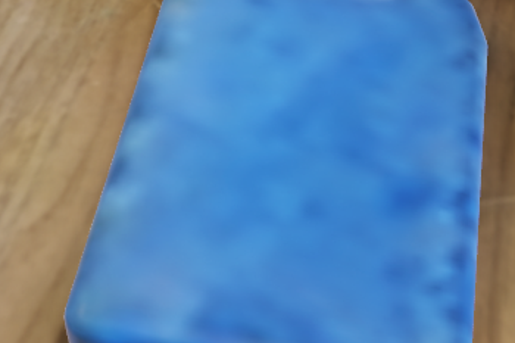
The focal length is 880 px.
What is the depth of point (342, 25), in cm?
23.6
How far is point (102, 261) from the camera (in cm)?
19.1
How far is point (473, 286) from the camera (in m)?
0.198
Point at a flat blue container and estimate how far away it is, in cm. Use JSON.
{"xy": [233, 250], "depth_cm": 19.5}
